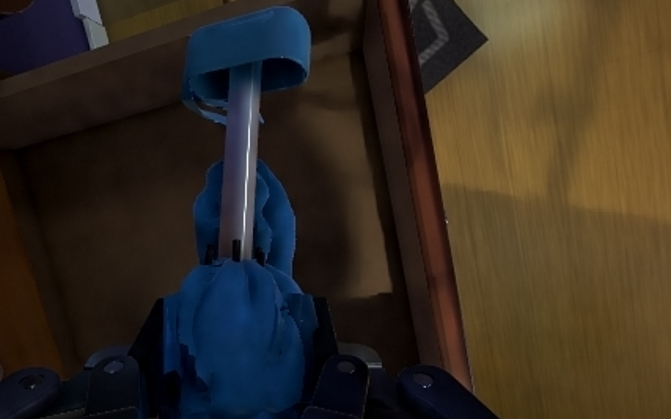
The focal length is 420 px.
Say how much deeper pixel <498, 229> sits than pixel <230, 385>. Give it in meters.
1.104 m.
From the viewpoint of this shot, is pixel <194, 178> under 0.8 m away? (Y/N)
Y.
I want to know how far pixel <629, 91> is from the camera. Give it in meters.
1.164 m.
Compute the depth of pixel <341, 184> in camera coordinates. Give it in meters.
0.384 m.
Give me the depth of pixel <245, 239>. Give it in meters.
0.134 m.
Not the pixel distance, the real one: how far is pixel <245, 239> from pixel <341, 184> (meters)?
0.255 m.
